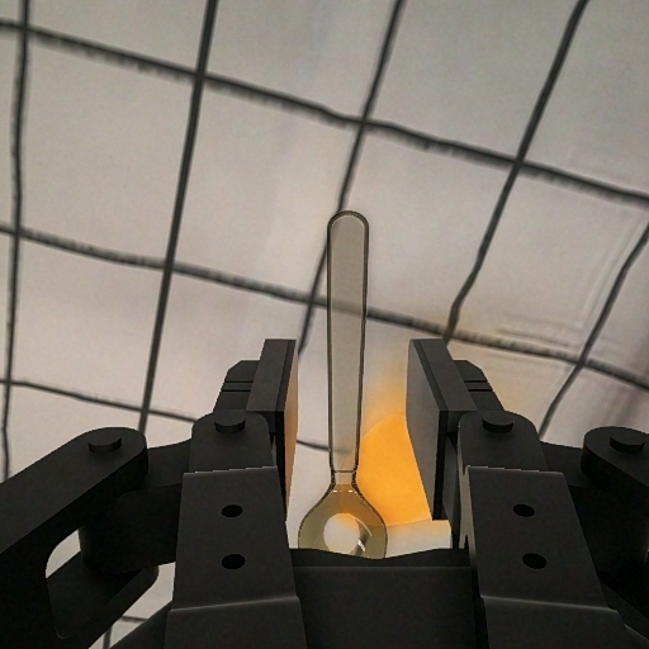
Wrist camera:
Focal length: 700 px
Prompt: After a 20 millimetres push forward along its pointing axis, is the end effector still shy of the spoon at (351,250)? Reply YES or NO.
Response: YES

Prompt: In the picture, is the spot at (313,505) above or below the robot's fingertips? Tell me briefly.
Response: In the picture, the spot at (313,505) is below the robot's fingertips.

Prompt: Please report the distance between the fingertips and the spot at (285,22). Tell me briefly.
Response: Estimated at 80 millimetres.

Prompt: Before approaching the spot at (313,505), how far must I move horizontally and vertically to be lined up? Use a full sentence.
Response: The offset is 10 millimetres to the left and 64 millimetres down.

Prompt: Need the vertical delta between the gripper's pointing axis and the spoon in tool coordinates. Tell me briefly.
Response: The spoon is 23 millimetres up.

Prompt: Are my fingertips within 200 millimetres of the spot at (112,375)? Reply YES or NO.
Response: YES

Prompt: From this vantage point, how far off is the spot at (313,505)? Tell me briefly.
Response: It's roughly 222 millimetres from the lens.

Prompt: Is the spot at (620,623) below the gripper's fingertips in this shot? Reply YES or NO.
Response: YES.

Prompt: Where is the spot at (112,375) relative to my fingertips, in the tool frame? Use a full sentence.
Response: Shift 66 millimetres to the left, 16 millimetres down and 43 millimetres forward.

